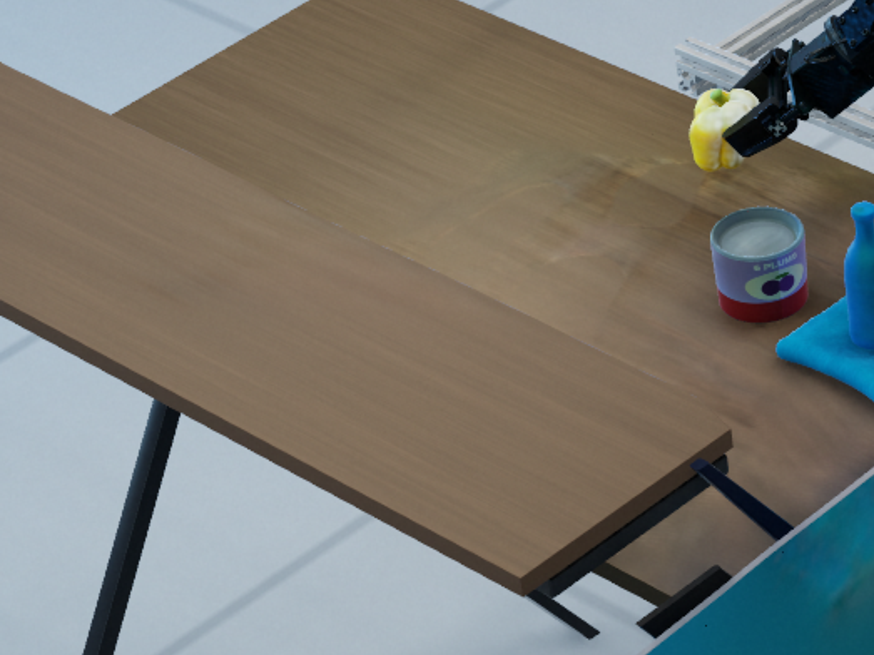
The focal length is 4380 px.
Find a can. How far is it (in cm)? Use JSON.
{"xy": [747, 264], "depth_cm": 303.9}
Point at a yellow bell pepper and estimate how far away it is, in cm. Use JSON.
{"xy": [717, 119], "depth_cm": 309.6}
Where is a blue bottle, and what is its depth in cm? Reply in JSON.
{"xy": [873, 281], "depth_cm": 297.0}
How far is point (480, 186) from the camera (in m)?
3.25
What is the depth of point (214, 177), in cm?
305.8
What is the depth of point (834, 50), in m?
3.07
